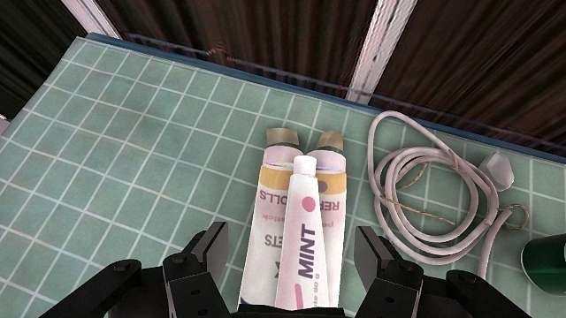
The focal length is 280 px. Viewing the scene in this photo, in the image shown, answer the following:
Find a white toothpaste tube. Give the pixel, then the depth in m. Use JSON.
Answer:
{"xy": [309, 286], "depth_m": 0.246}

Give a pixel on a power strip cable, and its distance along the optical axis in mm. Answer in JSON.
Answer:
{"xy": [482, 269], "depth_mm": 293}

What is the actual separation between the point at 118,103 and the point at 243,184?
0.22 meters

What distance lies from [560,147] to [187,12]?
777mm

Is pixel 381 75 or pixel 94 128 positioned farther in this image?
pixel 381 75

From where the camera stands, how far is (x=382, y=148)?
0.36 meters

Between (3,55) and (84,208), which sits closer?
(84,208)

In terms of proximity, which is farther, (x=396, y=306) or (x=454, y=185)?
(x=454, y=185)

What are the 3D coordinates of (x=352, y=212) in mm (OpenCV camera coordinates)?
(81, 63, 330)

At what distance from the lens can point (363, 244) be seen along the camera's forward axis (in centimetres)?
13.2

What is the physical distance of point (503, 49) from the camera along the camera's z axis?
43.3cm

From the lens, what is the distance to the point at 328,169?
0.30 meters

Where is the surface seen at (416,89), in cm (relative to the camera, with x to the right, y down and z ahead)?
(27.2, -14.2, 57.5)

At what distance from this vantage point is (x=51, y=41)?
2.205 feet

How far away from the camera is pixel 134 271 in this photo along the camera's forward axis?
97 millimetres

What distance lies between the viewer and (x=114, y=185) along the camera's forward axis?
1.146 ft

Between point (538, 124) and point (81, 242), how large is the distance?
0.76 meters

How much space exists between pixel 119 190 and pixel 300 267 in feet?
0.80

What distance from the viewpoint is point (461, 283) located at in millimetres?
94
